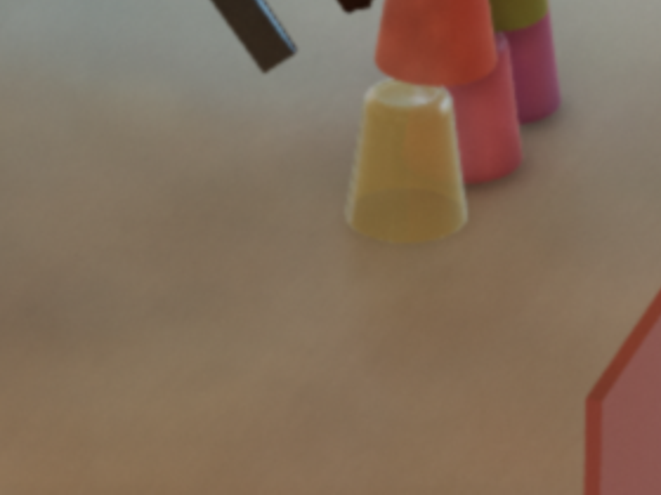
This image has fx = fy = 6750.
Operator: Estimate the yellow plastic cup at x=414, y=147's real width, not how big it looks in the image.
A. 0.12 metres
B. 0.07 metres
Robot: B.
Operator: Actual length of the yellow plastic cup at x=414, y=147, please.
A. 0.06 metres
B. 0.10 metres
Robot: B.
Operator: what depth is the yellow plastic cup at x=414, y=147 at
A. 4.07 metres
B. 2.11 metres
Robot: A.
